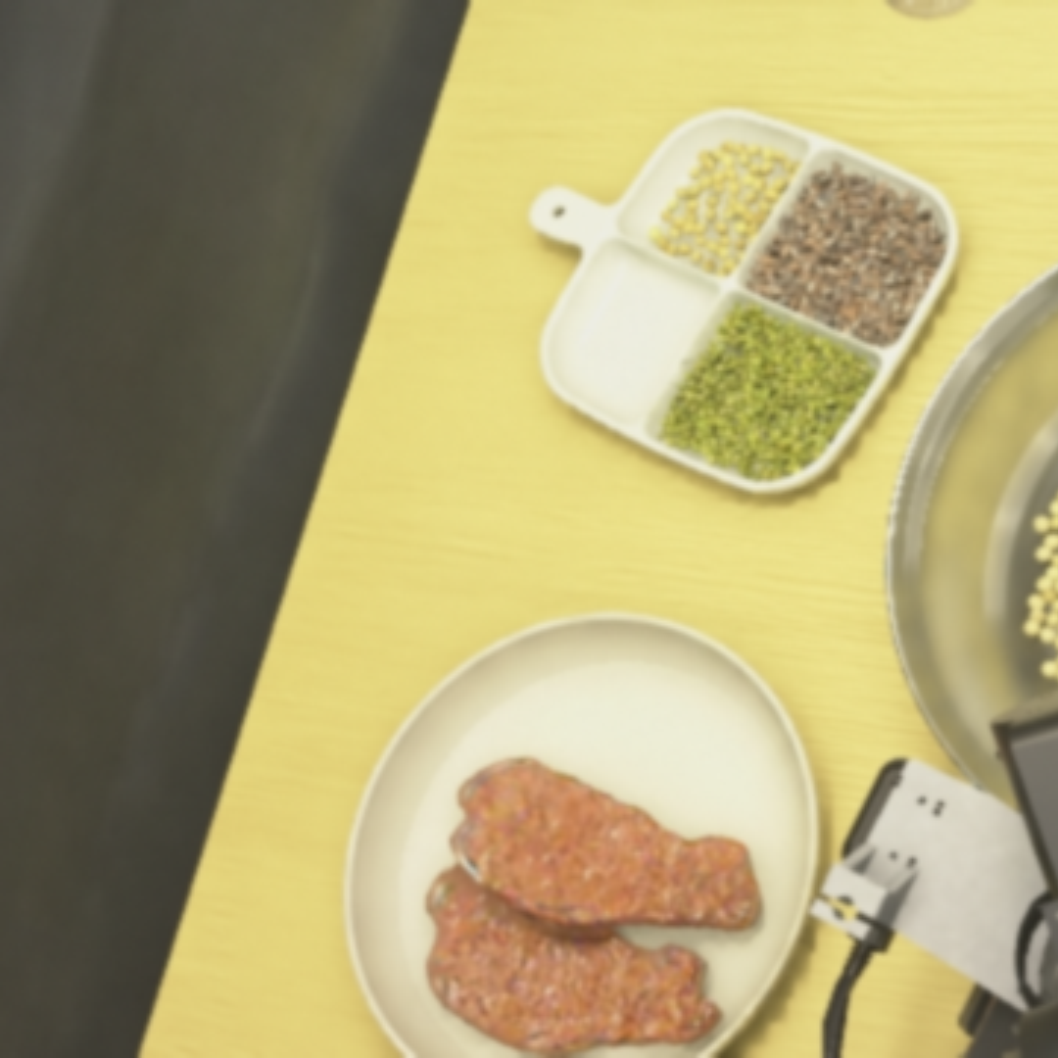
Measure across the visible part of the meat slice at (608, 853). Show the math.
Physical size ~ 5.7 cm
Edge pixels: (577, 931), (628, 805)
Apparent size = sqrt((628 - 577)**2 + (931 - 805)**2) = 136 px
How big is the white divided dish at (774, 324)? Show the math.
Physical size ~ 16.5 cm
Edge pixels: (639, 443), (797, 126)
Apparent size = sqrt((797 - 639)**2 + (443 - 126)**2) = 354 px
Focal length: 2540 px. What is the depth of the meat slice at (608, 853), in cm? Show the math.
Depth = focal length * physical size / apparent size = 2540 * 5.7 / 136 = 106.5 cm
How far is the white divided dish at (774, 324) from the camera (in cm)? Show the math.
Depth = focal length * physical size / apparent size = 2540 * 16.5 / 354 = 118.4 cm
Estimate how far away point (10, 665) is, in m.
1.111
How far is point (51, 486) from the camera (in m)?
1.121
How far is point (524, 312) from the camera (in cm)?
119.1
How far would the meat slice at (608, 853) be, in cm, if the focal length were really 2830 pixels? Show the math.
Depth = focal length * physical size / apparent size = 2830 * 5.7 / 136 = 118.6 cm
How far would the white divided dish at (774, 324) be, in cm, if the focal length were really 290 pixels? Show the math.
Depth = focal length * physical size / apparent size = 290 * 16.5 / 354 = 13.5 cm
